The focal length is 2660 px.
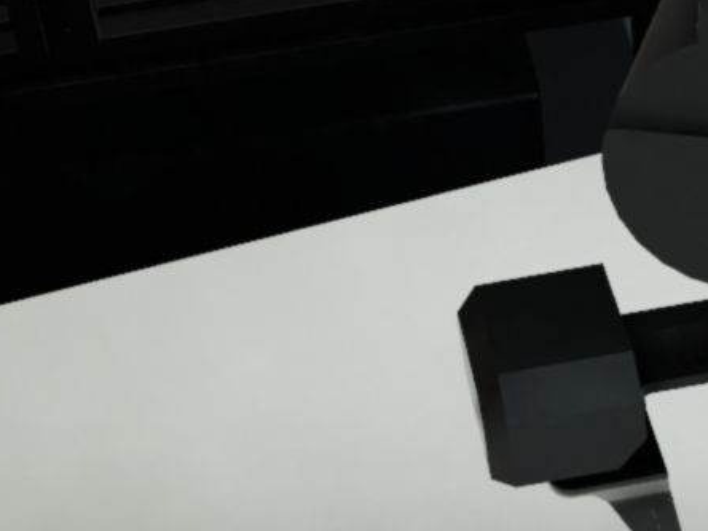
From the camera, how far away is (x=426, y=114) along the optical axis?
127.0 centimetres

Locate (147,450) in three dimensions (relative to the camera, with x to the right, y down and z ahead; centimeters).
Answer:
(-6.4, 5.7, 82.4)

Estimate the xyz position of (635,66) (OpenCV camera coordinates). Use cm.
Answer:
(5.8, -4.1, 54.5)

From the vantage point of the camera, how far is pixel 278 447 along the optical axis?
0.819m

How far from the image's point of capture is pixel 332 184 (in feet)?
4.241

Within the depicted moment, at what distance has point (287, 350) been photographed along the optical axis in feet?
2.782

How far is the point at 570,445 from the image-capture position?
642 millimetres

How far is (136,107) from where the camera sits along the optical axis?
4.248 ft

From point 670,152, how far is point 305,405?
309 mm

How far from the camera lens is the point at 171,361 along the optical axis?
0.850 meters

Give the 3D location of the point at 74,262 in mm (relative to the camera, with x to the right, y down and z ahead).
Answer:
(-137, -2, 1309)

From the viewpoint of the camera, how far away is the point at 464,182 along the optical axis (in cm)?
130.1

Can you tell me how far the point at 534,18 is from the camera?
1.036m
